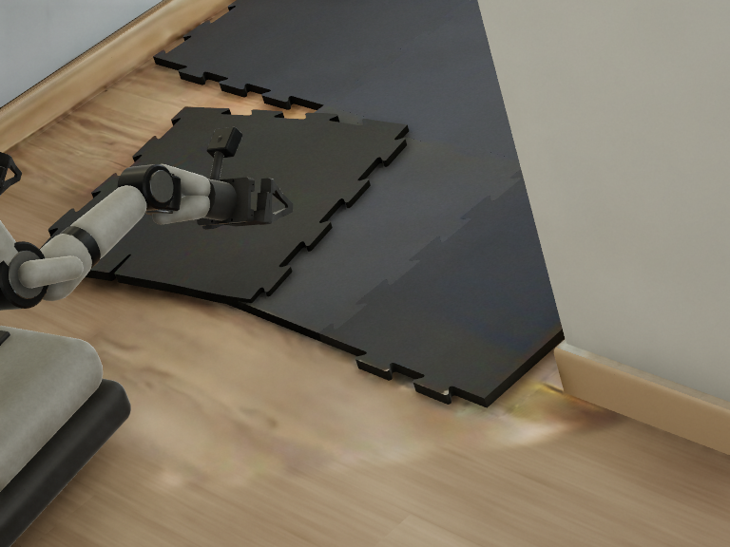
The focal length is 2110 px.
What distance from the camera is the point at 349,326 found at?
3.09 m

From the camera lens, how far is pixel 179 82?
154.08 inches

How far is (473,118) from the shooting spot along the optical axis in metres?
3.49

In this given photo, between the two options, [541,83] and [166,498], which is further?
[166,498]

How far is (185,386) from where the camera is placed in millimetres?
3103

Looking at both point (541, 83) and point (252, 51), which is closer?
point (541, 83)

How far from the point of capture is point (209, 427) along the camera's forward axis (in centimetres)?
300.3

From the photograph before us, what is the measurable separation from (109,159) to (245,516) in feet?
3.61

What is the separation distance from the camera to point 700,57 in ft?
7.56

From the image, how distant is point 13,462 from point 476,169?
0.94 m

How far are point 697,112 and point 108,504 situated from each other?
1.04 m

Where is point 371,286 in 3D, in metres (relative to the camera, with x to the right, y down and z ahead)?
(0.009, 0.019, 3.160)

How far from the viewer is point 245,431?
2973 mm

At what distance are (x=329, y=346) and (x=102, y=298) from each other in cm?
46.1

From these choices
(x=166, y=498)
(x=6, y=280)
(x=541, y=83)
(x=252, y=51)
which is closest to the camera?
(x=541, y=83)

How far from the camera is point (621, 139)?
2.48 metres

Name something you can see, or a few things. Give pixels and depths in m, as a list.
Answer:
- dark rubber tile (481,279): 3.099 m

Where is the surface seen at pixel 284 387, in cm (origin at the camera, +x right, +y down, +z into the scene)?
(-11.6, 16.5, 303.5)
